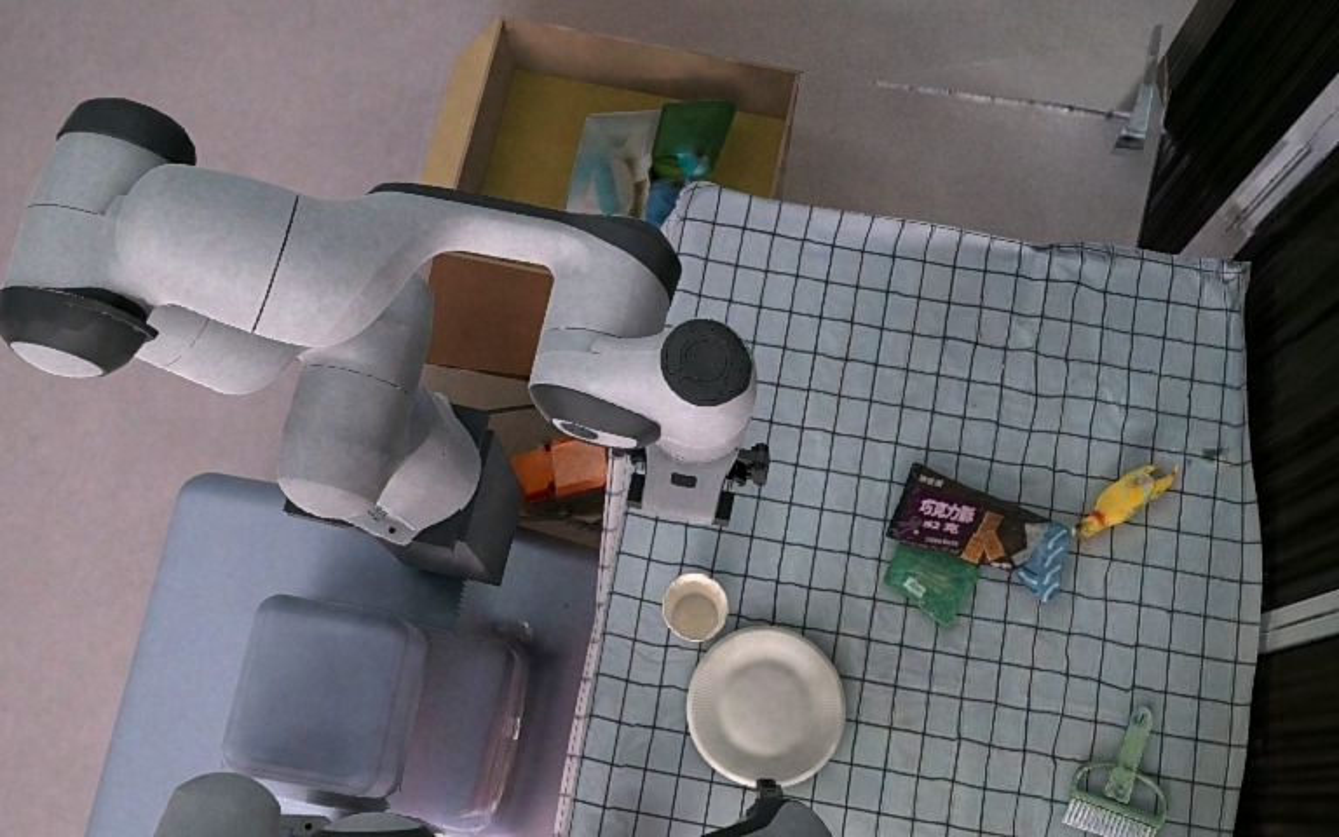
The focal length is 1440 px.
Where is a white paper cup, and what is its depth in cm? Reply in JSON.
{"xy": [684, 605], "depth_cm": 166.9}
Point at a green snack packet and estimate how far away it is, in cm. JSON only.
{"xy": [942, 595], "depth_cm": 165.2}
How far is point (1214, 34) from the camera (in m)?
2.394
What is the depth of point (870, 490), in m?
1.708
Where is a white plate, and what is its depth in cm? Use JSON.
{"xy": [736, 712], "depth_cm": 163.5}
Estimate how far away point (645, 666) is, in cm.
165.5
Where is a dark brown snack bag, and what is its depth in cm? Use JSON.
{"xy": [1039, 546], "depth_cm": 165.3}
